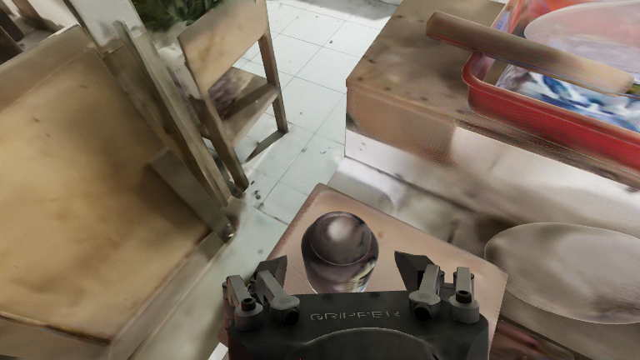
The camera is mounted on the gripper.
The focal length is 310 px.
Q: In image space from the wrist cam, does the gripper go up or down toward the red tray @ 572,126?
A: Up
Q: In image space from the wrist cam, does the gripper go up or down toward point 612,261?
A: Down
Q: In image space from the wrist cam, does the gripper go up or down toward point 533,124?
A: Up
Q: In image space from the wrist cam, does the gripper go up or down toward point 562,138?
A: Up
